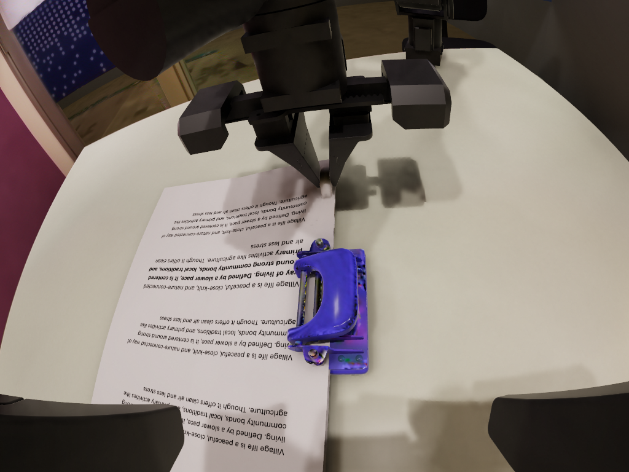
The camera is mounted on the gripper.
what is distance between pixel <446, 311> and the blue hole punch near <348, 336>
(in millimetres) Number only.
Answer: 77
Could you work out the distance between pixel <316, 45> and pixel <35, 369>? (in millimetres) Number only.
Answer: 419
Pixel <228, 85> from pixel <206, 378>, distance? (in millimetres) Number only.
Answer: 218
